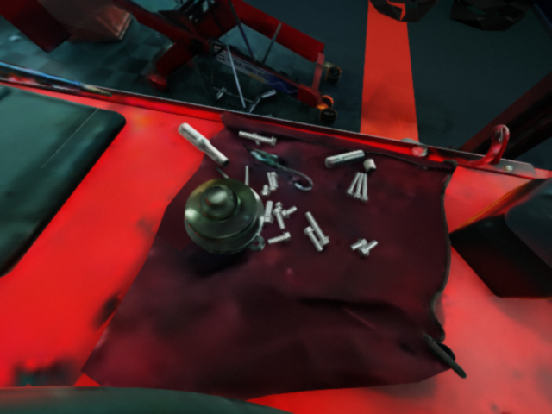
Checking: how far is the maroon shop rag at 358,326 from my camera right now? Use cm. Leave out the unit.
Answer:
16.7
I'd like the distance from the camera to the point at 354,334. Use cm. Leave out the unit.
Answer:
15.9
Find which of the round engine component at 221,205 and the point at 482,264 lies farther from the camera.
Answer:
point at 482,264
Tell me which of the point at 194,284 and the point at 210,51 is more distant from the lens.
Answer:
point at 210,51
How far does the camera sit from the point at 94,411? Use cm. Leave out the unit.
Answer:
6.9
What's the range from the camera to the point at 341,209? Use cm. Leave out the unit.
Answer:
23.4
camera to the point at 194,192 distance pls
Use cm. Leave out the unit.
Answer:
16.9
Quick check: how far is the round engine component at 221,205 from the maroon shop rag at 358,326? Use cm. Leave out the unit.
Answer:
14.7
